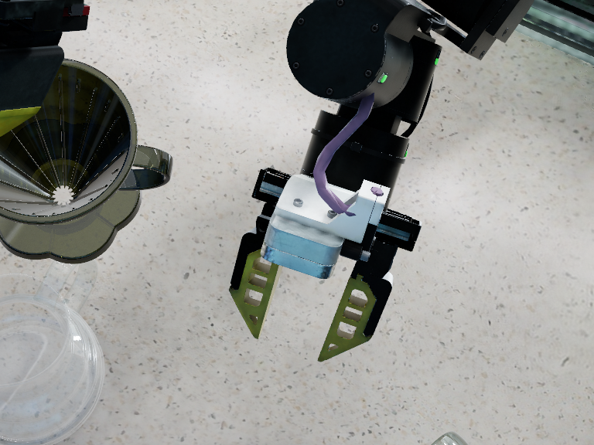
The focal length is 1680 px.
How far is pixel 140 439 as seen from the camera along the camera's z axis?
1.12 meters

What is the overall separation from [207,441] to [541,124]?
34.5 cm

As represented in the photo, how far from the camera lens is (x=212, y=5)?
1274mm

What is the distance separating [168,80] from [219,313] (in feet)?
0.63

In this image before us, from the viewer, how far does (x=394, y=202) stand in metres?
1.20

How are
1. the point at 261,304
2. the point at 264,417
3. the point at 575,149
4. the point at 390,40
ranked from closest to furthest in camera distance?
the point at 390,40 → the point at 261,304 → the point at 264,417 → the point at 575,149

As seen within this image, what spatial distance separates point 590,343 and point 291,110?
10.90 inches

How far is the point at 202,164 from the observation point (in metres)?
1.21

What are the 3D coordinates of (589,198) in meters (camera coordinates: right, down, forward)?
(0.211, -0.017, 1.209)

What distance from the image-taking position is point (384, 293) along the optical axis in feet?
3.22

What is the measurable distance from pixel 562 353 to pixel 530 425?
0.191 ft

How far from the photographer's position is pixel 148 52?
125.4 centimetres

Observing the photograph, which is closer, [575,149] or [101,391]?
[101,391]

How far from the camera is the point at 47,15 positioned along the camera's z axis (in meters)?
0.92

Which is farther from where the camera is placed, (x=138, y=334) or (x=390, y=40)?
(x=138, y=334)

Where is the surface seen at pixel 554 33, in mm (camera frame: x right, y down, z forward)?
(199, -146, 1296)

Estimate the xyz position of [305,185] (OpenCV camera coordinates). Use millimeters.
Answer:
(5, -21, 948)

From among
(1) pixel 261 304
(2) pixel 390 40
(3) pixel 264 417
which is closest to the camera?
(2) pixel 390 40

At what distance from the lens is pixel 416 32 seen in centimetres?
96.8

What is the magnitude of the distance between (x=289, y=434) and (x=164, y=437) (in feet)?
0.28

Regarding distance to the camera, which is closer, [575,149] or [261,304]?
[261,304]

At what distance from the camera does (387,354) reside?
115.2 centimetres

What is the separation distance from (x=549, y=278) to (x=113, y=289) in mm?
306
